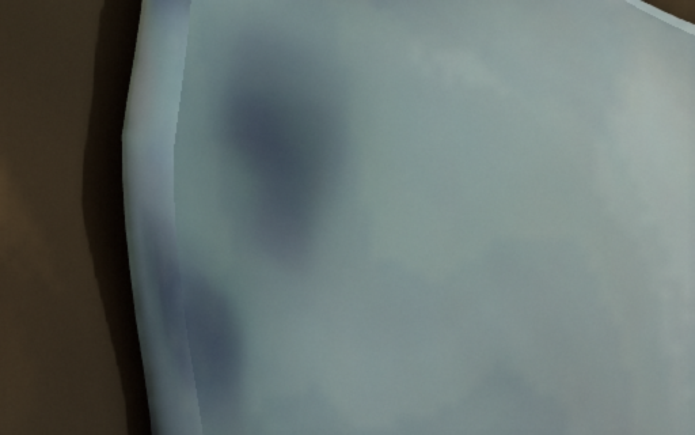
Which of the surface at x=200, y=80 or the surface at x=671, y=197 is the shorter distance from the camera?
surface at x=200, y=80

If you measured straight from the surface at x=569, y=415 to the surface at x=200, y=80 with a ruler, what would you get? Give it in cm.
6.5

How far do you reckon the surface at x=606, y=195 is from the surface at x=197, y=22? Give it in cm.
6.1

